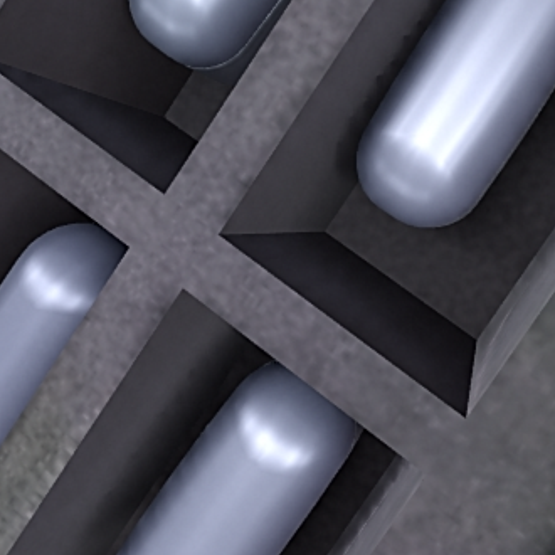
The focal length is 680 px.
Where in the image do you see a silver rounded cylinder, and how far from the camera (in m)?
[523, 21], 0.098 m

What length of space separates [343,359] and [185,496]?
0.143 ft

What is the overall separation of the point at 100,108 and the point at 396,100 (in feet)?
0.19

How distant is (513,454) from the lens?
0.289 ft

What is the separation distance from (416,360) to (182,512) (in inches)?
1.90

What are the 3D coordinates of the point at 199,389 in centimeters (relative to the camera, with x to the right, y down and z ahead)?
(-1.5, 2.3, 15.2)

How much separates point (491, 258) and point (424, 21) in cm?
5.6

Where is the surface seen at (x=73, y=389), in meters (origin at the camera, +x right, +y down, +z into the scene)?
(-0.029, 0.016, 0.108)

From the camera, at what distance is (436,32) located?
0.10 meters

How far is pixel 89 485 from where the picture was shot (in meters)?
0.13

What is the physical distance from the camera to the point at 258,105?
0.10 m

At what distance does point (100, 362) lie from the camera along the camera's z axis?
0.11m

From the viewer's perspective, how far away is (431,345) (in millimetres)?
117

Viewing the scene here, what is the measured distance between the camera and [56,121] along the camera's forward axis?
0.11 metres

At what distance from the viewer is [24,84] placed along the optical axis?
112 mm
